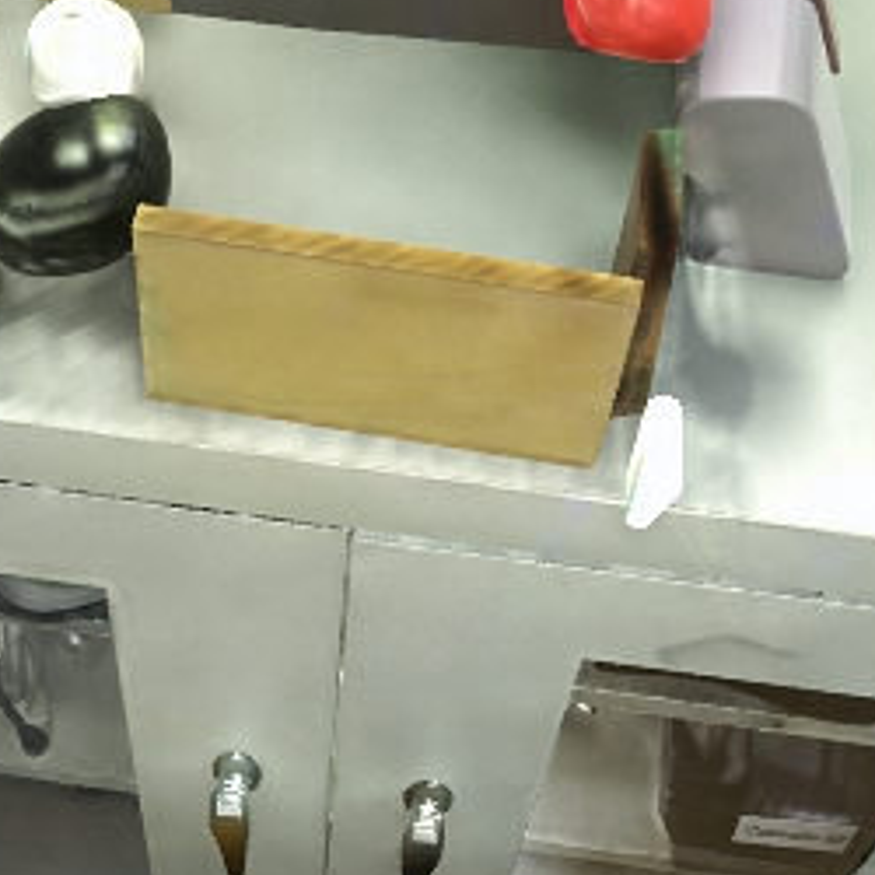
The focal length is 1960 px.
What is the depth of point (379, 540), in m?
0.875
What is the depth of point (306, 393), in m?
0.811
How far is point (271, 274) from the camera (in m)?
0.748
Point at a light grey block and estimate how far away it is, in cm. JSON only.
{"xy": [764, 211], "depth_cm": 84.2}
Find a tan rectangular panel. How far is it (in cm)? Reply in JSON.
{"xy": [463, 313], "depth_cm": 74.8}
